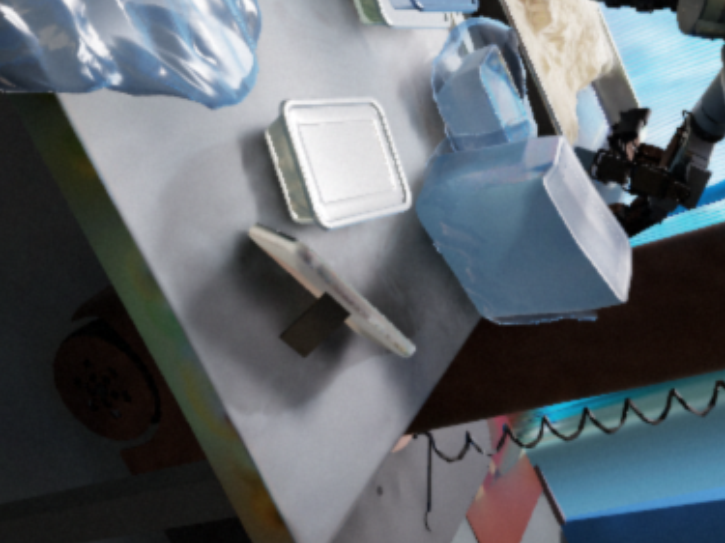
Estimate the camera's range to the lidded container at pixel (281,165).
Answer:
The distance between the lens and the lidded container at pixel (281,165) is 74.4 cm.
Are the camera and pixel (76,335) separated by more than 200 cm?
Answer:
no
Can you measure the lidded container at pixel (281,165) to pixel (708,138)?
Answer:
The actual distance between the lidded container at pixel (281,165) and pixel (708,138) is close to 48.8 cm.
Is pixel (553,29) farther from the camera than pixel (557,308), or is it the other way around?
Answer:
In terms of distance to the camera, between pixel (553,29) and pixel (557,308) the larger belongs to pixel (553,29).
